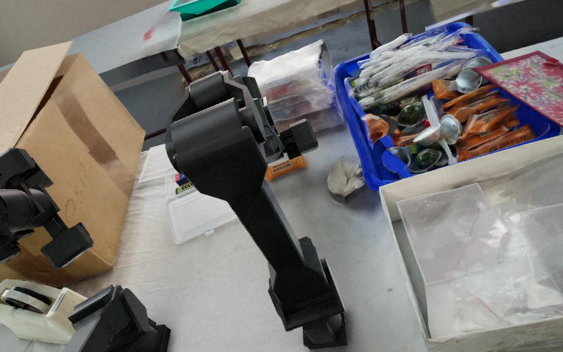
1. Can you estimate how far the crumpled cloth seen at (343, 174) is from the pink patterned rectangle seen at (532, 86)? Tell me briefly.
I'd say 14.0 inches.
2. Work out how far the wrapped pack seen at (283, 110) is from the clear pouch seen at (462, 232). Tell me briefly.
Straight line: 17.8 inches.
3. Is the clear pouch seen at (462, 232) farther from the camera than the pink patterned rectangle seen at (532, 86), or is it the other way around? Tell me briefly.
It's the pink patterned rectangle.
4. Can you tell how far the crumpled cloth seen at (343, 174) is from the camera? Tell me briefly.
29.6 inches or so.
